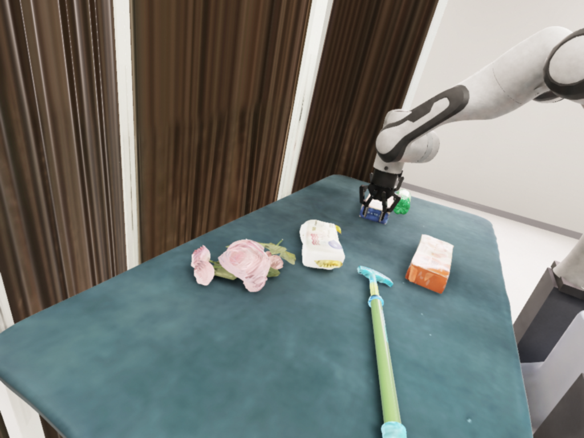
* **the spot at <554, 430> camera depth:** 58.7 centimeters
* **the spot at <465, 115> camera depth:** 67.3 centimeters
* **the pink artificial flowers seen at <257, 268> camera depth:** 58.9 centimeters
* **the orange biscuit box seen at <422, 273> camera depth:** 73.8 centimeters
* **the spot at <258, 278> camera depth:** 59.3 centimeters
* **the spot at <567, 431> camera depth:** 54.8 centimeters
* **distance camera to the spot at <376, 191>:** 99.3 centimeters
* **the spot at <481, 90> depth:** 64.0 centimeters
